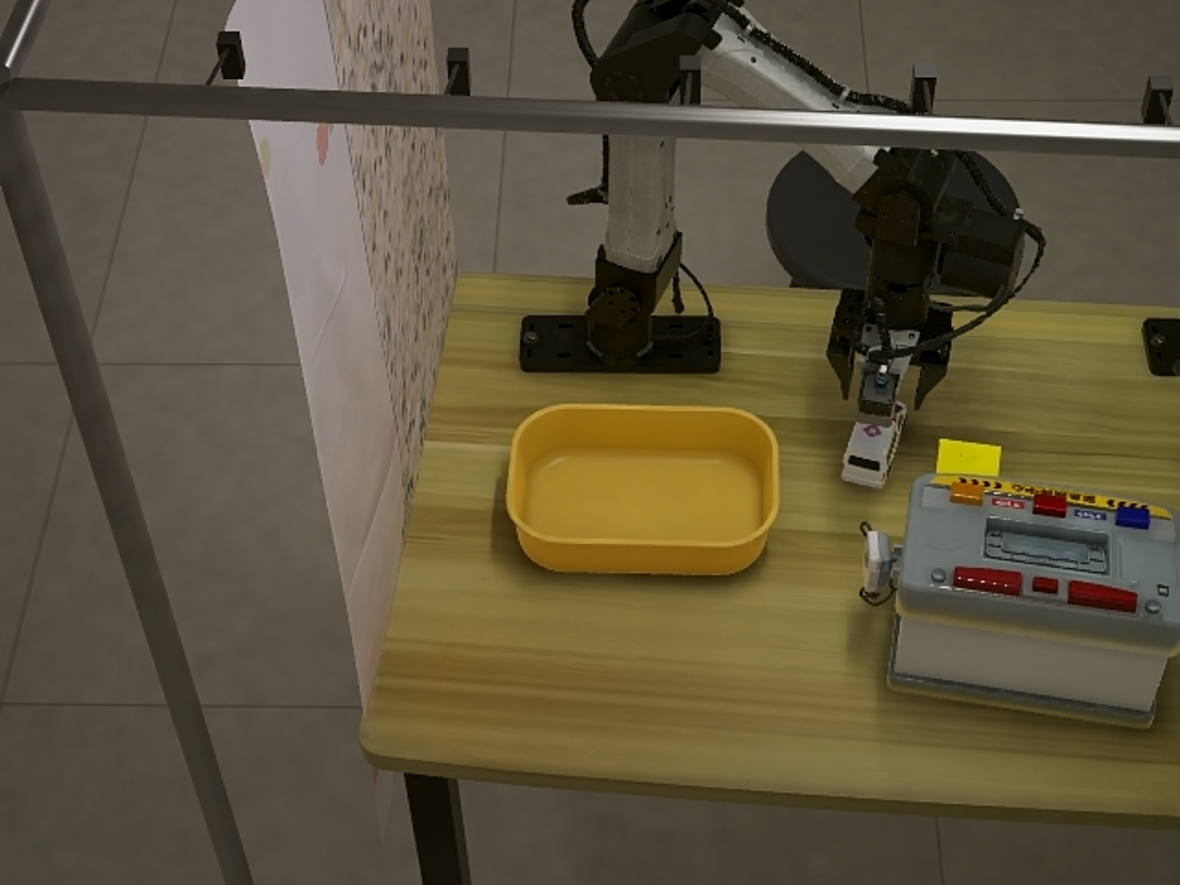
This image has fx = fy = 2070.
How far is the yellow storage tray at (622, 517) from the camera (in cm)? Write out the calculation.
Actual size ≈ 24.8 cm
Edges: (507, 486), (779, 492)
Apparent size = √((779 − 507)² + (492 − 486)²) = 272 px
Depth = focal length × actual size / apparent size = 2070 × 24.8 / 272 = 188.7 cm
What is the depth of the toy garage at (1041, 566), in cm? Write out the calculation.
Actual size ≈ 19.6 cm
Edges: (1019, 709), (1054, 483)
Apparent size = √((1054 − 1019)² + (709 − 483)²) = 229 px
Depth = focal length × actual size / apparent size = 2070 × 19.6 / 229 = 177.2 cm
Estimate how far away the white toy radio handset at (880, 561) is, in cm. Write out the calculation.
Actual size ≈ 5.2 cm
Edges: (880, 531), (880, 591)
Apparent size = 591 − 531 = 60 px
Depth = focal length × actual size / apparent size = 2070 × 5.2 / 60 = 179.4 cm
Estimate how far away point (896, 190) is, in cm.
171.7
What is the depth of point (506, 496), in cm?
186.7
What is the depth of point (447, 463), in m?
1.974
